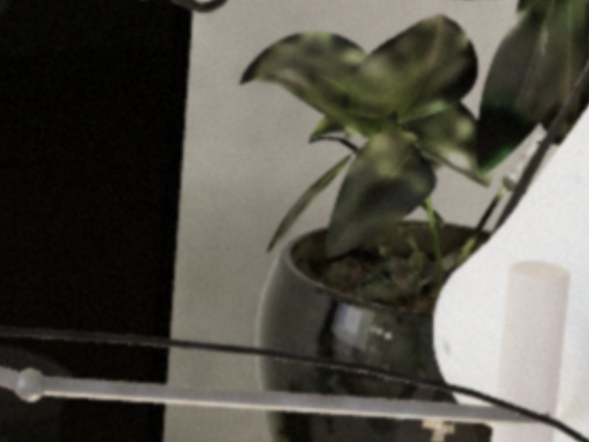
### Estimate how far from the lens the plant near (398, 266) is. [metres]
About 3.61 meters.

### Compute the depth of pixel (165, 146) in camera coordinates. [metres]
About 3.42 meters.

### the camera and pixel (564, 297) more than 3.1 meters apart?
No.

### Please report the distance between the lens and pixel (177, 388). [metres]
About 2.21 meters.

